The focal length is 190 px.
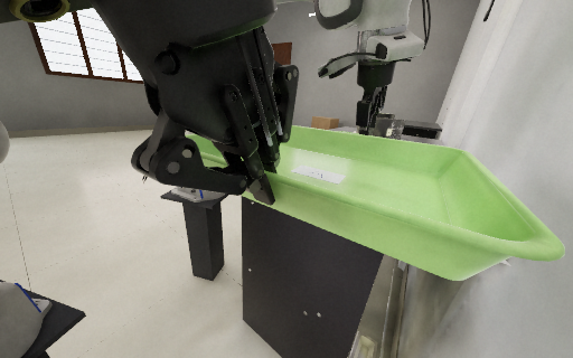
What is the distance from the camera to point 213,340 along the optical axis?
0.73 meters

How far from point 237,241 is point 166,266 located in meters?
0.40

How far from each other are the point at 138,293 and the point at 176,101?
1162mm

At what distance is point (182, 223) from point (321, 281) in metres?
1.22

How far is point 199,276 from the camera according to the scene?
977 millimetres

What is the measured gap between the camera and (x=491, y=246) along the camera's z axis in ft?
0.30

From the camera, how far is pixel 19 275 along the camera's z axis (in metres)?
0.91

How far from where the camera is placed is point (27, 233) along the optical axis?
1.16 m

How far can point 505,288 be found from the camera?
0.26m

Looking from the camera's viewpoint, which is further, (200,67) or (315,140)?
(315,140)

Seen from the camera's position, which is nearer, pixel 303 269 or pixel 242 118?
pixel 242 118

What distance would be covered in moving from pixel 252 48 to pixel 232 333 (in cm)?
97.0

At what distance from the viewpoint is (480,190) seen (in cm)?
17.4

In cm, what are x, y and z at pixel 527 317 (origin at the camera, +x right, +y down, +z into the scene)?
(26.1, 15.0, 20.7)

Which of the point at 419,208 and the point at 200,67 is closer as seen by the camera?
the point at 200,67

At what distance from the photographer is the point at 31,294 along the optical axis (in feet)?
1.25

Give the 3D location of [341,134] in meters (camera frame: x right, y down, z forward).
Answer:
(0.109, -0.087, 0.375)
